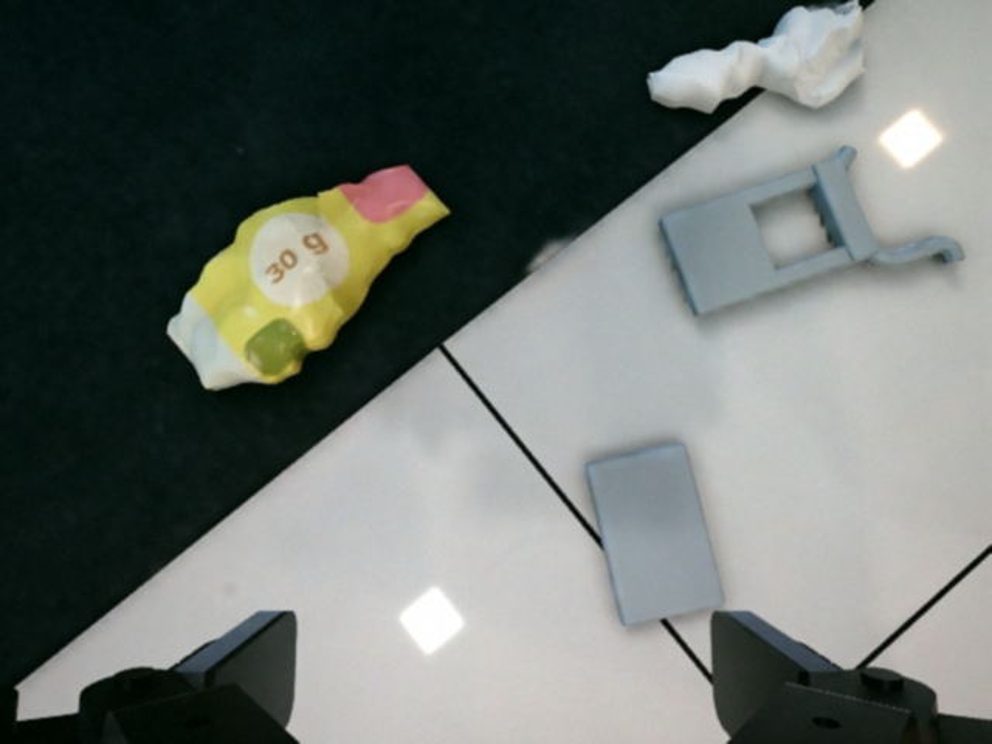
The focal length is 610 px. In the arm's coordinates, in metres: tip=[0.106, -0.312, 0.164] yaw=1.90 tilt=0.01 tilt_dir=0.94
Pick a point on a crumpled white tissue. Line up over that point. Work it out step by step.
Crumpled white tissue: at (786, 65)
Going straight down, the gripper lands at: (498, 540)
Error right in the picture ≈ 0.135 m
Error up in the picture ≈ 0.219 m
Picture right, in the arm's axes = (cos(yaw), sin(yaw)) = (cos(1.90), sin(1.90)) = (-0.323, 0.946)
Picture up, in the arm's axes = (-sin(yaw), cos(yaw)) = (-0.946, -0.323)
Move = error right * picture right + error up * picture up = 0.135 * (-0.323, 0.946) + 0.219 * (-0.946, -0.323) = (-0.251, 0.057) m
New position = tip + move = (0.106, -0.312) + (-0.251, 0.057) = (-0.145, -0.255) m
Distance to move = sqrt((-0.251)^2 + 0.057^2) = 0.257 m
Lined up before the move (within 0.02 m)? 0.257 >= 0.02, so no
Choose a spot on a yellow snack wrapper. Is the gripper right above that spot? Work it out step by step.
Yellow snack wrapper: at (330, 253)
Going straight down, the gripper lands at: (498, 540)
Error right in the picture ≈ -0.073 m
Error up in the picture ≈ 0.127 m
Picture right, in the arm's axes = (cos(yaw), sin(yaw)) = (cos(1.90), sin(1.90)) = (-0.323, 0.946)
Picture up, in the arm's axes = (-sin(yaw), cos(yaw)) = (-0.946, -0.323)
Move = error right * picture right + error up * picture up = -0.073 * (-0.323, 0.946) + 0.127 * (-0.946, -0.323) = (-0.097, -0.110) m
New position = tip + move = (0.106, -0.312) + (-0.097, -0.110) = (0.009, -0.422) m
Distance to move = sqrt((-0.097)^2 + (-0.110)^2) = 0.147 m
Lined up (within 0.02 m)? 0.147 >= 0.02, so no
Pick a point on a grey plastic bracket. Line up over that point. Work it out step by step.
Grey plastic bracket: at (724, 245)
Going straight down, the gripper lands at: (498, 540)
Error right in the picture ≈ 0.105 m
Error up in the picture ≈ 0.135 m
Picture right, in the arm's axes = (cos(yaw), sin(yaw)) = (cos(1.90), sin(1.90)) = (-0.323, 0.946)
Picture up, in the arm's axes = (-sin(yaw), cos(yaw)) = (-0.946, -0.323)
Move = error right * picture right + error up * picture up = 0.105 * (-0.323, 0.946) + 0.135 * (-0.946, -0.323) = (-0.162, 0.056) m
New position = tip + move = (0.106, -0.312) + (-0.162, 0.056) = (-0.056, -0.256) m
Distance to move = sqrt((-0.162)^2 + 0.056^2) = 0.171 m
Lined up before the move (within 0.02 m)? 0.171 >= 0.02, so no
